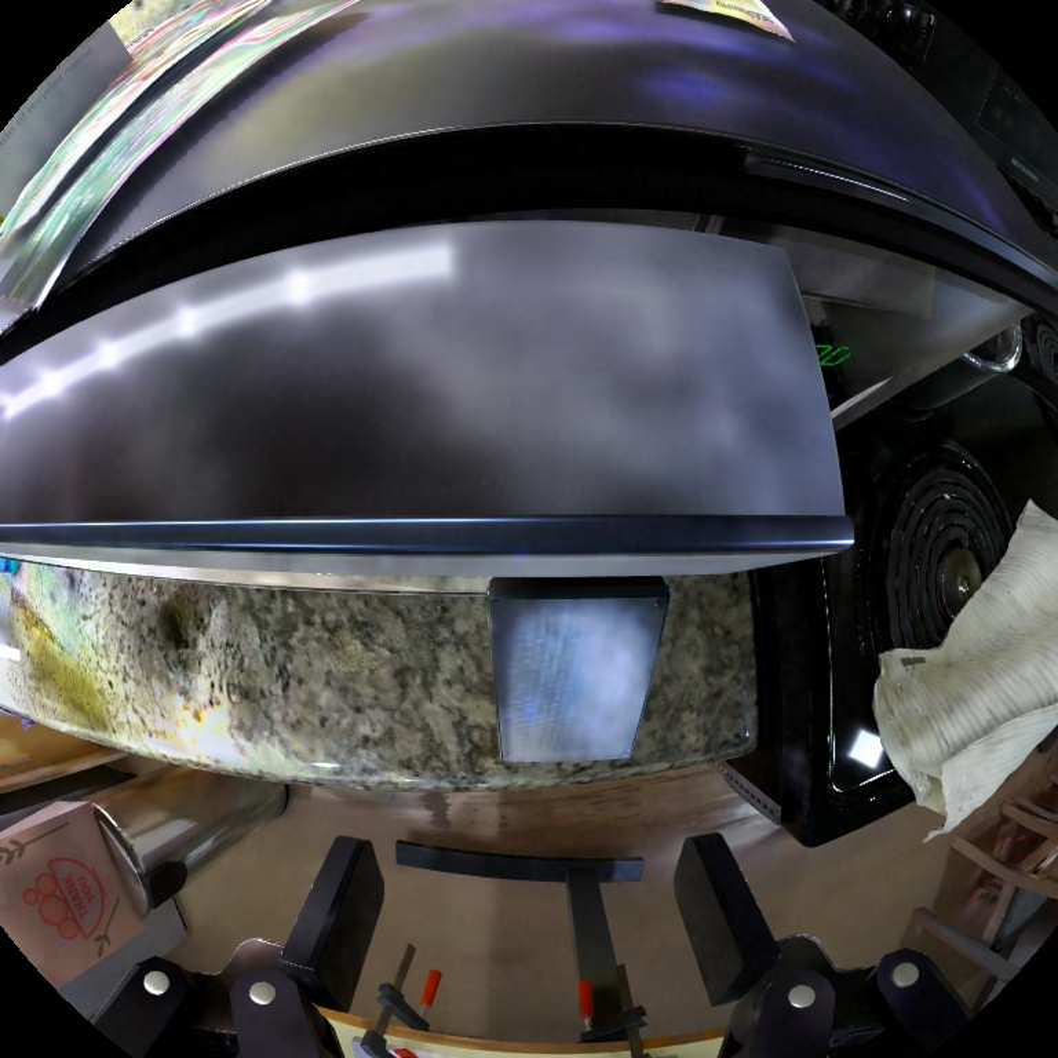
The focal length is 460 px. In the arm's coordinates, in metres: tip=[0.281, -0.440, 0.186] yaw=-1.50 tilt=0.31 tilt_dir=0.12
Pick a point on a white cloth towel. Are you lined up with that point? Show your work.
White cloth towel: pixel (987, 670)
Where the gripper would land: (535, 681)
Gap right in the image ≈ 0.328 m
Gap up in the image ≈ -0.012 m (measured parallel to the ground, though from here the point appears above the landing spot)
Image right, in the arm's axes = (cos(yaw), sin(yaw)) = (cos(-1.50), sin(-1.50)) = (0.071, -0.997)
Image up, in the arm's axes = (-sin(yaw), cos(yaw)) = (0.997, 0.071)
Move = gap right × image right + gap up × image up = 0.328 × (0.071, -0.997) + (-0.012) × (0.997, 0.071) = (0.011, -0.328) m
Goal = tip + move = (0.281, -0.440) + (0.011, -0.328) = (0.292, -0.768) m
Length of the move = √(0.011² + (-0.328)²) = 0.328 m
Lined up (within 0.02 m)? 0.328 ≥ 0.02, so no
